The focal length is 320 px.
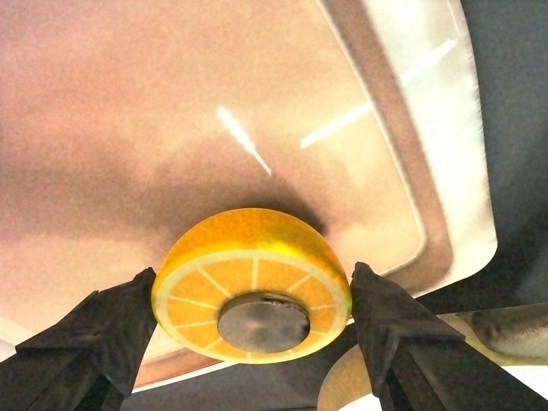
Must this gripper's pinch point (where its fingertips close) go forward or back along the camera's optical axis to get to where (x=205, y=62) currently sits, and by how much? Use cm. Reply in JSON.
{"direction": "back", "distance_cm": 2.0}

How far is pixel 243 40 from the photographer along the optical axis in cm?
6.8

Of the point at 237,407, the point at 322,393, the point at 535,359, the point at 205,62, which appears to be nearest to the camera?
the point at 205,62

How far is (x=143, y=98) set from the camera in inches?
3.00

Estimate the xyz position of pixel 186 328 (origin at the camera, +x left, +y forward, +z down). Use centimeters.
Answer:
(2.4, 8.6, 3.3)

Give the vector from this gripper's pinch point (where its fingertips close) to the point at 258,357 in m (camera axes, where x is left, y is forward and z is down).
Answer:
(-0.001, 0.004, 0.026)

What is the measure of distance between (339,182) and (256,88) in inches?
1.38

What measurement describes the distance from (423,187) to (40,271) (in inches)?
5.25

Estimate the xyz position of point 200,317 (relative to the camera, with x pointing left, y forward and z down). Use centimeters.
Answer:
(1.9, 8.2, 2.9)

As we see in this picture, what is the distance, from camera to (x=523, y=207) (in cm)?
9.8

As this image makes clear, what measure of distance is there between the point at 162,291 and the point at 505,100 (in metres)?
0.095

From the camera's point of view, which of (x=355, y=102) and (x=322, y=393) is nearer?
(x=355, y=102)

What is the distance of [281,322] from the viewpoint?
0.078 metres

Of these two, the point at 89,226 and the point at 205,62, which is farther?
the point at 89,226

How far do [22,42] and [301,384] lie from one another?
0.617ft

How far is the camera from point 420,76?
6.2 centimetres

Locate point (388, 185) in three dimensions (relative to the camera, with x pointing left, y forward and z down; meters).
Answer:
(-0.033, 0.091, -0.006)

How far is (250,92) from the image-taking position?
2.95 inches

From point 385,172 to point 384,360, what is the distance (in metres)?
0.048

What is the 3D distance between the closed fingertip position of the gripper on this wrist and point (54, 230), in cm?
6.9

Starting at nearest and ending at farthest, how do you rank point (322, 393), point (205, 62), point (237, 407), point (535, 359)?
point (205, 62) → point (535, 359) → point (322, 393) → point (237, 407)

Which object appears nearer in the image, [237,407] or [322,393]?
[322,393]

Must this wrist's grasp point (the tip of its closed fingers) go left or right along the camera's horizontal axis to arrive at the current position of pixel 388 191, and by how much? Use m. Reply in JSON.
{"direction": "right", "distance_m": 0.039}

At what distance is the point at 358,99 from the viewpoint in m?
0.076

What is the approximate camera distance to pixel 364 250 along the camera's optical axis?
107 mm

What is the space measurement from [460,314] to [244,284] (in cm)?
8.8

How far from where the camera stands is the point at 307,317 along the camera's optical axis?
79mm
